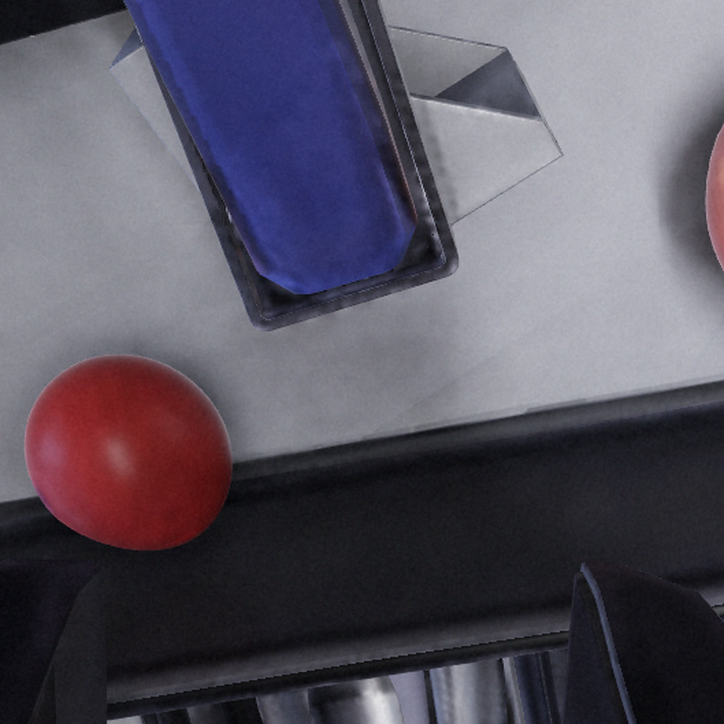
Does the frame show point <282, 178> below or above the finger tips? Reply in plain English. Point <282, 178> appears above the finger tips in the frame.
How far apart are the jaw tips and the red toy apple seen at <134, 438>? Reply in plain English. The fingertips are 64 millimetres from the red toy apple seen at <134, 438>.
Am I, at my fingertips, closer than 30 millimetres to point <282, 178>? no
